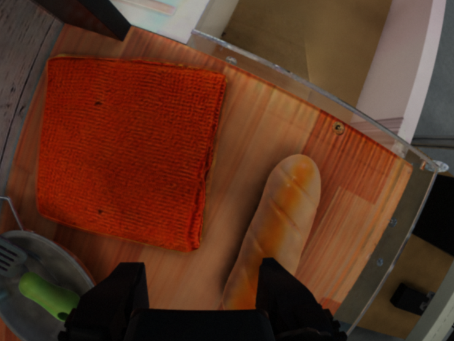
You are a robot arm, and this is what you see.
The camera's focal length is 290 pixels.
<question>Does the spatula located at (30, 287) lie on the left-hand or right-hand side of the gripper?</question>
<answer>left</answer>
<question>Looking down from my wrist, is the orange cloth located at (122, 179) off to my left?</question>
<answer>yes</answer>
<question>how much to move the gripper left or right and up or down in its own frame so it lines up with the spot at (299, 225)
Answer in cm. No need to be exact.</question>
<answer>5 to the right / 2 up</answer>
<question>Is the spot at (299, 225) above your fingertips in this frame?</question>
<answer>yes</answer>
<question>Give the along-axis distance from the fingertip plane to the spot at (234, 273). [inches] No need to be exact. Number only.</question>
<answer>1</answer>
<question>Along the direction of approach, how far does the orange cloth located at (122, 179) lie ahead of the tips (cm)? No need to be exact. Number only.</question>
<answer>4</answer>
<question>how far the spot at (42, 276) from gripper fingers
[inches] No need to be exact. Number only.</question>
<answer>5</answer>
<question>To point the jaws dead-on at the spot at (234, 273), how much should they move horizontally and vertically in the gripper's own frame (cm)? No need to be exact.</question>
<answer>2 to the right / 1 down</answer>
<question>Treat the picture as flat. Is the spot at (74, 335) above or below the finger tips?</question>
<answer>below</answer>
